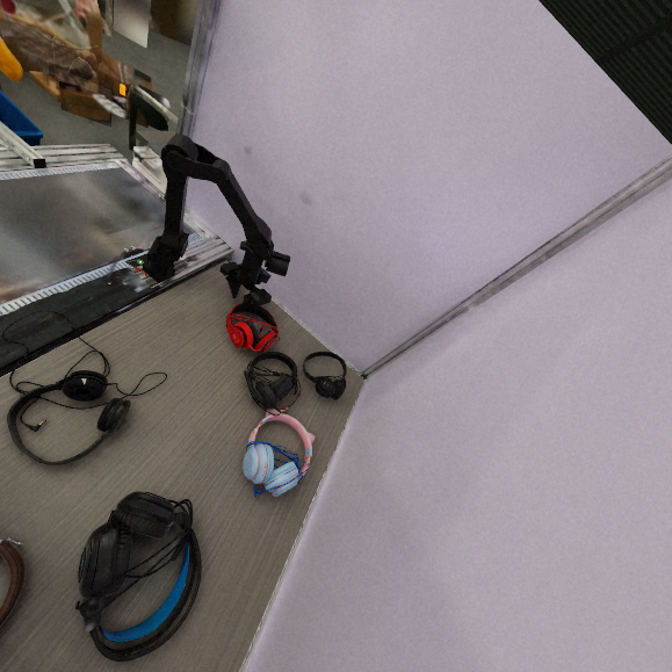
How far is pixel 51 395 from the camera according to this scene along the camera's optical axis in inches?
21.44

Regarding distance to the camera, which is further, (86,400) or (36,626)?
(86,400)

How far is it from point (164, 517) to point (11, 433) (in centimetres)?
31.3

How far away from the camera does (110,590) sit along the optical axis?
41.9cm

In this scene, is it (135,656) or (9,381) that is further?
(9,381)

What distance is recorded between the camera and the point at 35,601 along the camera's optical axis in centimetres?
41.6

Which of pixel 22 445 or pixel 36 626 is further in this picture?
pixel 22 445

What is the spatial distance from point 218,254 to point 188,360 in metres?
0.465

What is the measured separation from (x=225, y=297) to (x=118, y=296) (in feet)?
0.973

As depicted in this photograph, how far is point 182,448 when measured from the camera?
634mm

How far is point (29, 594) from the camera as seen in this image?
416mm

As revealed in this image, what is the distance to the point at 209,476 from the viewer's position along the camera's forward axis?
0.638m

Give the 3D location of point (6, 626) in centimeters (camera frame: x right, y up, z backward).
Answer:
(-49.0, -42.6, -39.2)

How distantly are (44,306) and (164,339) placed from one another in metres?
0.254

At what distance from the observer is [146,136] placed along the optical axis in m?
1.124

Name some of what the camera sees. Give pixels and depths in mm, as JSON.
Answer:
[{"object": "black headphones", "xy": [103, 547], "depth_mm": 422}, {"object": "red headphones", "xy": [244, 337], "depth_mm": 806}]

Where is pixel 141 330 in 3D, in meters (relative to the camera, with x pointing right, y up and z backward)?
(-0.530, 0.017, -0.713)

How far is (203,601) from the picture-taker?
52.9cm
